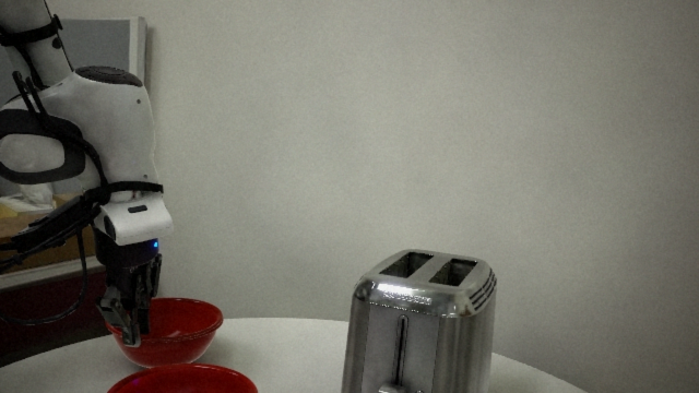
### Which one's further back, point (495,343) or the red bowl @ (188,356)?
point (495,343)

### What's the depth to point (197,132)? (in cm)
approximately 143.5 cm

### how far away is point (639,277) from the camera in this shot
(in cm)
approximately 95.6 cm

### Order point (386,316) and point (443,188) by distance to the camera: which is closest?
point (386,316)

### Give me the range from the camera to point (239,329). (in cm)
approximately 103.9 cm

